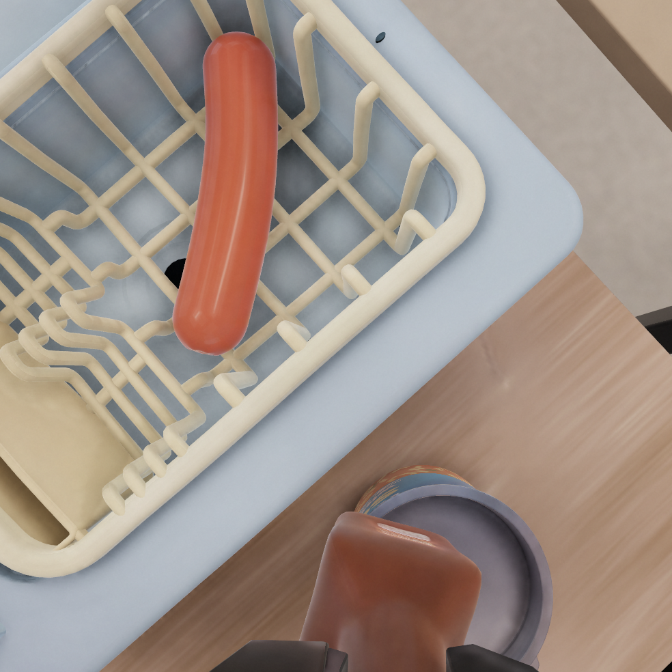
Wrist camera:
What's the camera depth reading for the yellow dish rack near (71,461)? -> 21.0 cm.
How far is the red toy food near (246,186) from me, looking through this camera? -> 22.7 cm.
What's the camera's distance to pixel (193,475)? -> 19.2 cm.
Pixel (464,553) is how far from the camera? -> 20.4 cm.
